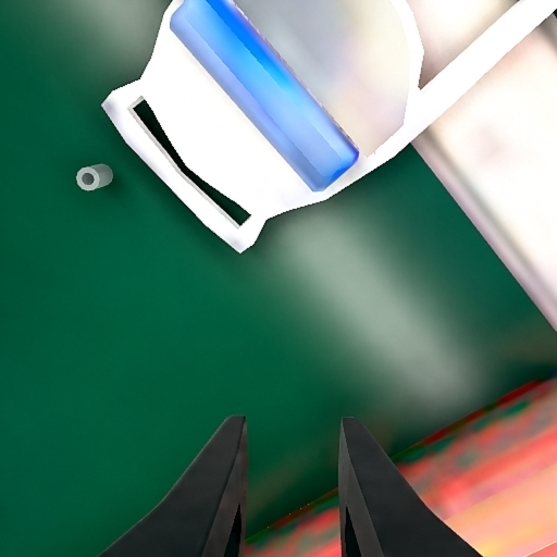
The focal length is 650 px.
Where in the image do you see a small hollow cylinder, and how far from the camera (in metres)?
[86,180], 0.145 metres

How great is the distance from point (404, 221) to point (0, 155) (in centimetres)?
9.7

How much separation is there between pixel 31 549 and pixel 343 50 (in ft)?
0.51

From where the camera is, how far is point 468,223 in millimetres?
153

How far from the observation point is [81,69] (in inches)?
5.82

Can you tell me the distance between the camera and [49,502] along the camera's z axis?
17.6cm

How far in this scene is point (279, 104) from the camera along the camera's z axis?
13.1cm

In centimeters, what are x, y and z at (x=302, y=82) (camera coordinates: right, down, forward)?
(0.5, -4.1, 13.6)

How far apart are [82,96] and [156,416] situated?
0.266 feet

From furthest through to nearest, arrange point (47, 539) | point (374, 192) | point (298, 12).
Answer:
point (47, 539)
point (374, 192)
point (298, 12)

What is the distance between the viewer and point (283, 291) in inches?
6.25

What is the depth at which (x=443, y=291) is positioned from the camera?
15.7cm

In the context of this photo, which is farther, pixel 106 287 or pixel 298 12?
pixel 106 287

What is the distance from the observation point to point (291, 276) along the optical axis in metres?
0.16

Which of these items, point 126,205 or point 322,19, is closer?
point 322,19

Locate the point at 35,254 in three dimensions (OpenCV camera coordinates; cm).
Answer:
(-6.0, -0.6, 15.9)

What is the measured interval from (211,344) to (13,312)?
0.05 metres

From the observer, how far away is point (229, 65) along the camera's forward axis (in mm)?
130
